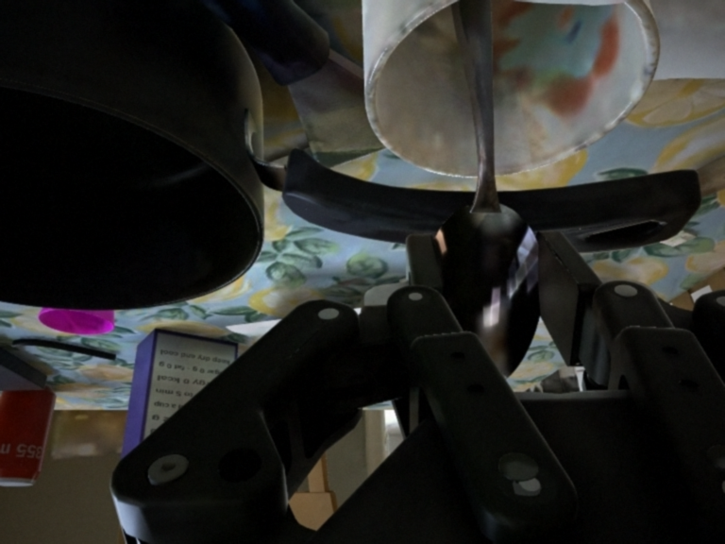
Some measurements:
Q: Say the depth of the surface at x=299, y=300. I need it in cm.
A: 56.4 cm
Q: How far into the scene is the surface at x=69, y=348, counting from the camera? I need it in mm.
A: 646 mm
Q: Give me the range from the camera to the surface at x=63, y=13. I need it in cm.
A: 19.7 cm
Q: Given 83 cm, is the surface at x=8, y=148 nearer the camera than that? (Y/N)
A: Y
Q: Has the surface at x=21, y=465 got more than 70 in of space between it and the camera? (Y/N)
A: N
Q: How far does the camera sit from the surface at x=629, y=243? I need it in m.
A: 0.231 m
